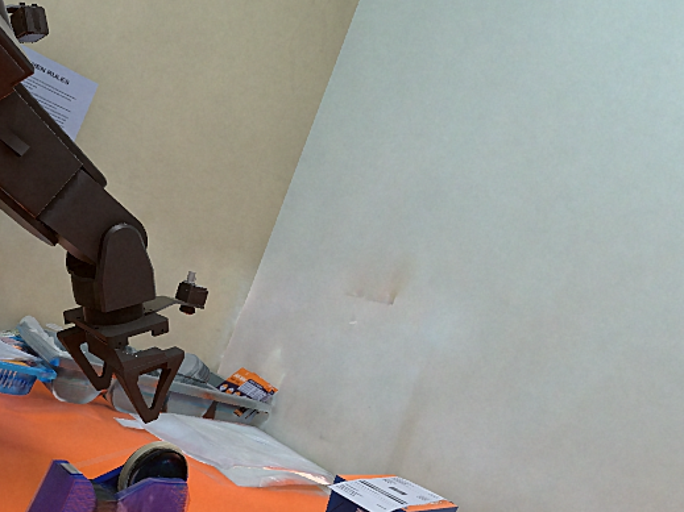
- Camera-to-tape dispenser at (56, 499) range, in metres? Roughly is fine.
- 0.62 meters
- Which one is more in the foreground, the point at (168, 352) or the point at (23, 357)?
- The point at (168, 352)
- Given the point at (100, 216) and the point at (353, 477), return the one farther from the camera.
- The point at (353, 477)
